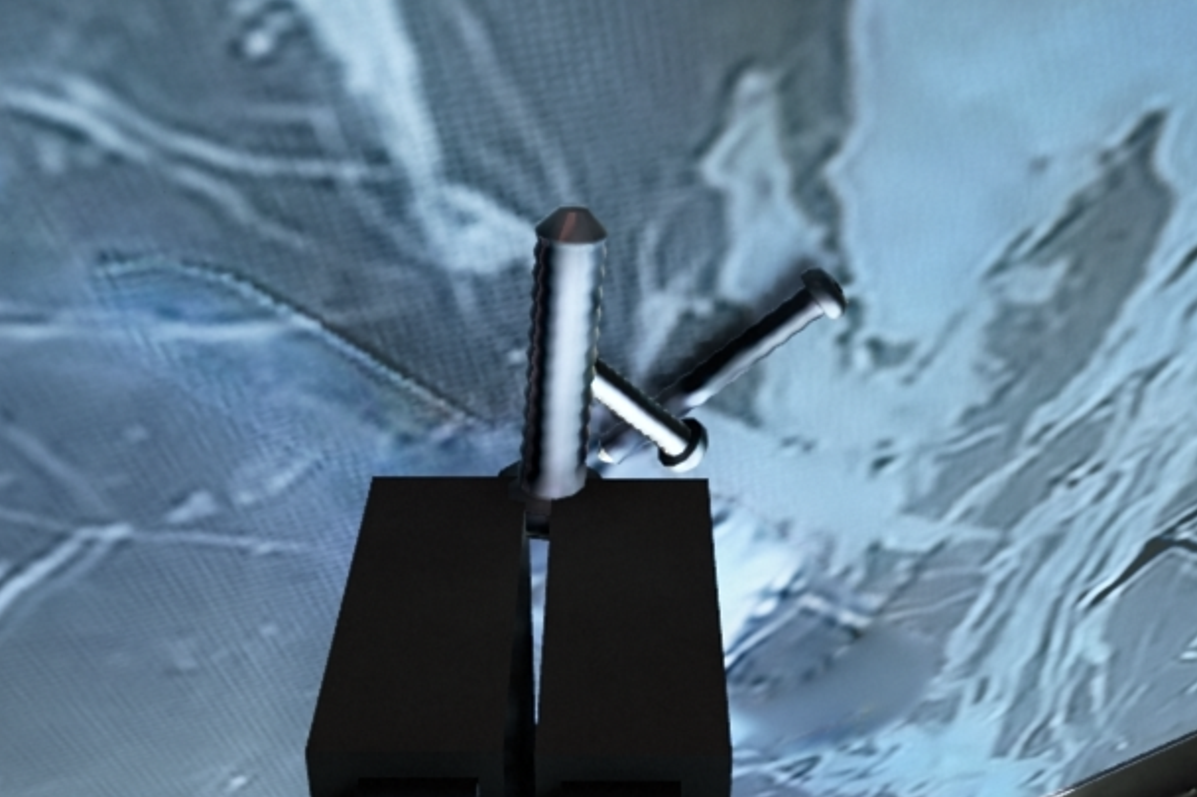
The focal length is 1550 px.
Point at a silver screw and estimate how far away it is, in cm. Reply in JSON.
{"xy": [564, 311], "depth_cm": 6.4}
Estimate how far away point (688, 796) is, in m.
0.055
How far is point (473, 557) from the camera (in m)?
0.064
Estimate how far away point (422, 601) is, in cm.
6.1
